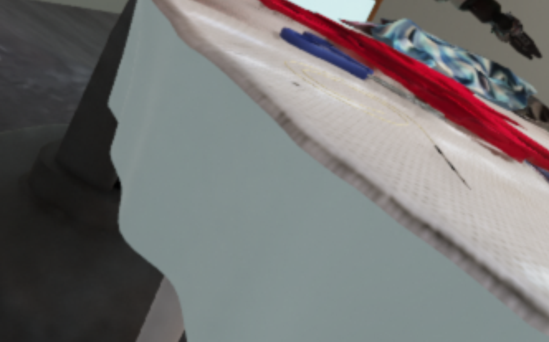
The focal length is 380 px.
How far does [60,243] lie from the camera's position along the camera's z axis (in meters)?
0.730

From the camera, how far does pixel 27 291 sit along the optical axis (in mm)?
665

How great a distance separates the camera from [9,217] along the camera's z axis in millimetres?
738

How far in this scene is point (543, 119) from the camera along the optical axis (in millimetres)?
786

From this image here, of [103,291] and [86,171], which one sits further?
[86,171]

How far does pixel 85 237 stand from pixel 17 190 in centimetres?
15.6

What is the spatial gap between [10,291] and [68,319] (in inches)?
3.56

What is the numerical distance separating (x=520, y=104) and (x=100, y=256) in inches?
36.07

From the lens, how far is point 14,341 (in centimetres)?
67.1

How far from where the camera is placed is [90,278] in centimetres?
70.2

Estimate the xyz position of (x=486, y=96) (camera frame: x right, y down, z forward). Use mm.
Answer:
(479, -170, 764)

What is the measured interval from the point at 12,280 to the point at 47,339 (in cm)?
10.3

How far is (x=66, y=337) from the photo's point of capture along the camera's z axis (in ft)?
2.221

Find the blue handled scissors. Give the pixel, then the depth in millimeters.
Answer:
(334, 55), 233 millimeters

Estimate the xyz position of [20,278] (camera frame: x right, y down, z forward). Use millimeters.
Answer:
(-364, 149, 671)

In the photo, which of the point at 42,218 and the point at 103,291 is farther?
the point at 42,218

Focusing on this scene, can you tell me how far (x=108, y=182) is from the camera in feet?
2.439

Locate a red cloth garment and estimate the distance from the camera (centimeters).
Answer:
(513, 142), 24.5 centimeters

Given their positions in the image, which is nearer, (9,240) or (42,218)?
(9,240)
